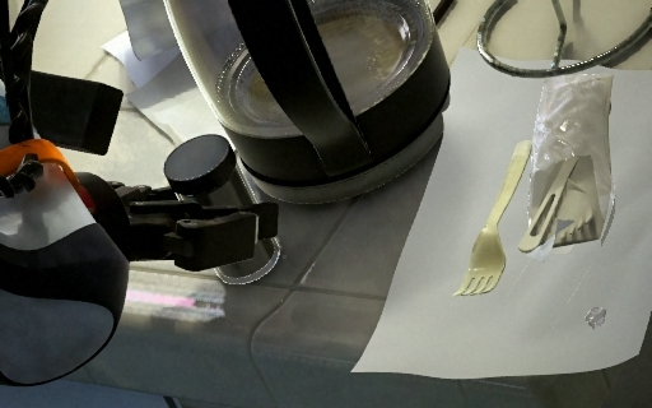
Measure how far the point at column 71, row 236 and the point at column 166, row 43 are from each other. Report lengths in m. No need to be exact.
Answer: 0.6
Can you measure the point at column 89, row 324 to the cream plastic fork at column 490, row 249 in m? No need to be exact.
Answer: 0.3
Quick sanity check: the point at column 265, row 394 more than 1 m out from the camera?
Answer: Yes.
Estimate how far from the lens the cream plastic fork at column 490, row 249 is. Report lengths in m. No need to be exact.
Answer: 1.4
